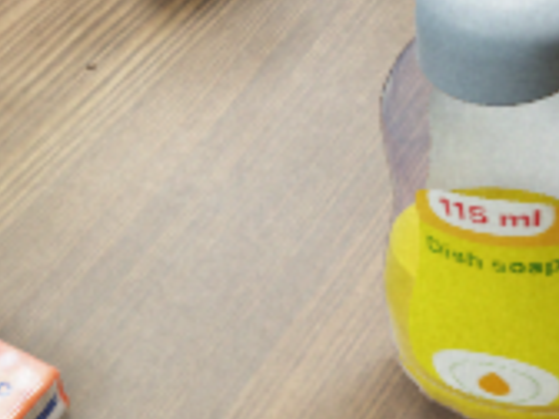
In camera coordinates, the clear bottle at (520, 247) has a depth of 26.0 cm.
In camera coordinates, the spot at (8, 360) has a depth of 34.3 cm.
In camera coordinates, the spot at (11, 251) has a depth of 40.8 cm.
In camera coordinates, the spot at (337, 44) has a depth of 45.2 cm.
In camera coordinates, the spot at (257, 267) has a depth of 38.6 cm.
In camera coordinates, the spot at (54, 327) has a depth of 38.3 cm.
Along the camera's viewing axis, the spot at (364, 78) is 43.7 cm out.
